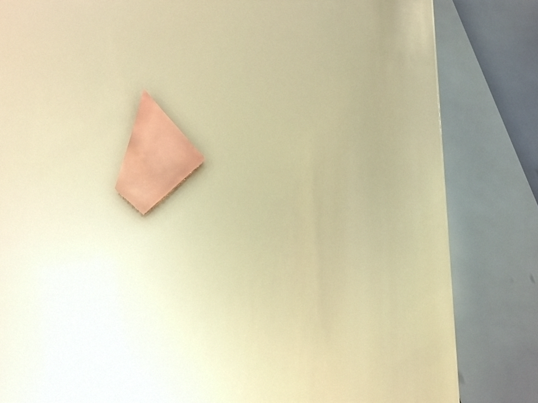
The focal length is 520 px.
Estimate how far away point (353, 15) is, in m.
0.178
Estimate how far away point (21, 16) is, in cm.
14.9
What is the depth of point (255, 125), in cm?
15.2
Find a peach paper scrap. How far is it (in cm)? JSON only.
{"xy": [152, 155], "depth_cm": 14.0}
